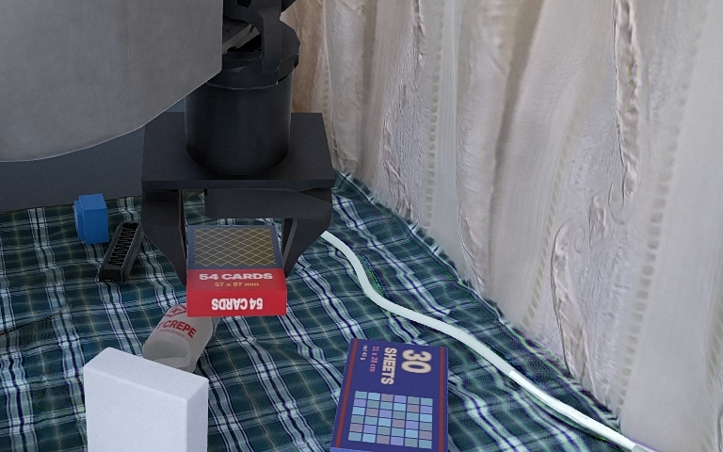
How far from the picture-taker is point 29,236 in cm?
74.9

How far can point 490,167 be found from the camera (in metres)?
0.626

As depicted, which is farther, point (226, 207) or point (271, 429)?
point (271, 429)

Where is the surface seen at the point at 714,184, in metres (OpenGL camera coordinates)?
(0.176, 0.021, -0.441)

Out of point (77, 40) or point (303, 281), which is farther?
point (303, 281)

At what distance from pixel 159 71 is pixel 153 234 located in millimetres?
146

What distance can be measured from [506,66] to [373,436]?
0.857ft

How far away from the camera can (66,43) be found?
312mm

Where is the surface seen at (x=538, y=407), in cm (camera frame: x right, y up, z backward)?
(11.6, -11.8, -57.9)

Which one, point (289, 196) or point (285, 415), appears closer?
point (289, 196)

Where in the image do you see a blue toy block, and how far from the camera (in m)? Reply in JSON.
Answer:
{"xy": [85, 220], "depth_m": 0.729}

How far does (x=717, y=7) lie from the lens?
0.420m

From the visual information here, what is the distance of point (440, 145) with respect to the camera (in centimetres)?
71.1

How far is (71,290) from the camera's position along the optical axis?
67.2 centimetres

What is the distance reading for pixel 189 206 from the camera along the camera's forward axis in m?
0.814

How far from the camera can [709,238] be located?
17.81 inches

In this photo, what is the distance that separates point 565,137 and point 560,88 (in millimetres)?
33

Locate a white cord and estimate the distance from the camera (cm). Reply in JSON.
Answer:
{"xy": [522, 381], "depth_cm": 59.1}

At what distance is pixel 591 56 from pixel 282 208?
0.224m
